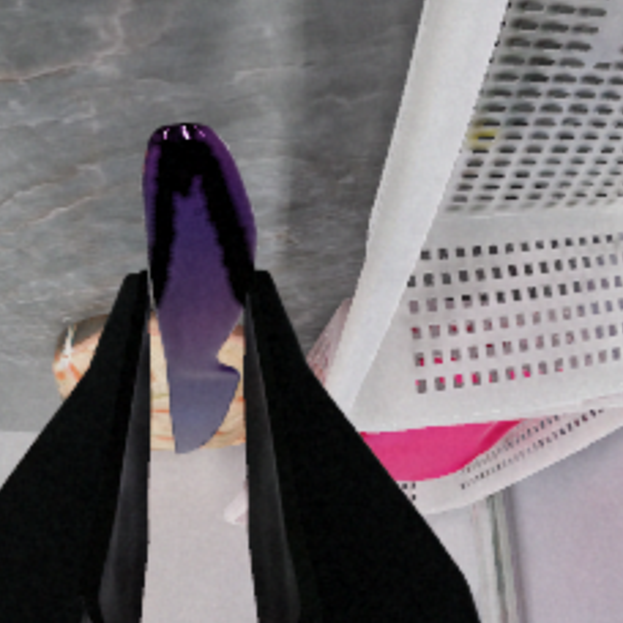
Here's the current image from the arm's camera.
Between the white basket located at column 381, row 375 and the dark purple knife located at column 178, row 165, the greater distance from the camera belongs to the white basket.
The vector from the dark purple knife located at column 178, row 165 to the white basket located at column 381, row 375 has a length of 0.244m.
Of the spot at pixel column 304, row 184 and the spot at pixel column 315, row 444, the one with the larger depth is the spot at pixel column 304, row 184.
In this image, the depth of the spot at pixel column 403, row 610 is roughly 0.074m.
